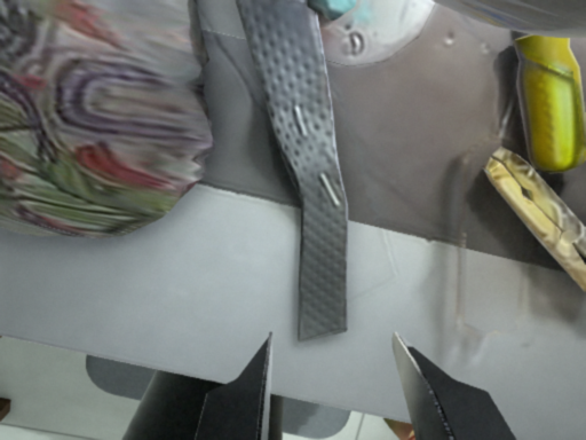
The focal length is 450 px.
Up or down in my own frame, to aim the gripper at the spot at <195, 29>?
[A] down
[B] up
[B]

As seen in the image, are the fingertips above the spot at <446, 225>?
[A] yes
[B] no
[B]

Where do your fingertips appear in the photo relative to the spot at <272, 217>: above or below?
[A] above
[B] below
[B]

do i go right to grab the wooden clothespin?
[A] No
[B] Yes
[B]

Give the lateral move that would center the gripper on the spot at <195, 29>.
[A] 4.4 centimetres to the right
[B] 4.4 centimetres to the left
[B]

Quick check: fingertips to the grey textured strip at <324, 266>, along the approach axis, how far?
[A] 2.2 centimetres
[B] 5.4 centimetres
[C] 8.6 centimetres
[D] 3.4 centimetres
[B]

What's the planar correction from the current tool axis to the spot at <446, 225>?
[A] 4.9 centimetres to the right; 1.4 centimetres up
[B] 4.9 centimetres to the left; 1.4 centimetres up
[A]

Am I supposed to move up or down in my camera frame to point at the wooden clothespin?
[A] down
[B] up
[B]

